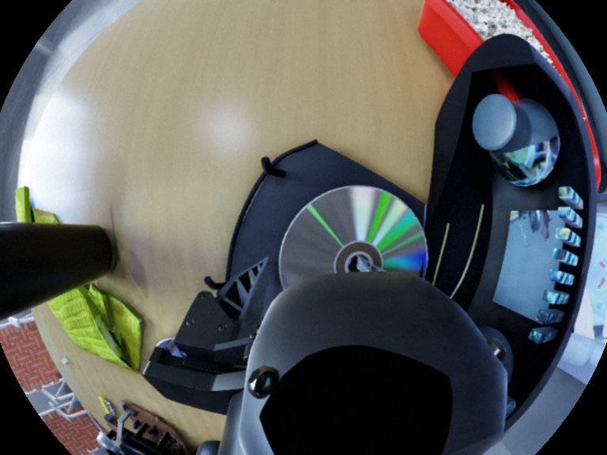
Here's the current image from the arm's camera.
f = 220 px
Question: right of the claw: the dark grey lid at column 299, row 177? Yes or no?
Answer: No

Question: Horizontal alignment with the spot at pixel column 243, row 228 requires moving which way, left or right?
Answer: Easy: left.

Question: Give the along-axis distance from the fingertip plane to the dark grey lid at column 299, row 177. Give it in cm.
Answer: 2.9cm in the pointing direction.

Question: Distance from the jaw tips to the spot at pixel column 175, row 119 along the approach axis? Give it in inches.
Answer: The spot at pixel column 175, row 119: 2.4in.

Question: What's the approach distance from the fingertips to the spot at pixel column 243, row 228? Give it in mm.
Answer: Roughly 15mm ahead of the tips.

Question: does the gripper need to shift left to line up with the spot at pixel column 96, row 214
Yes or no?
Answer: Yes

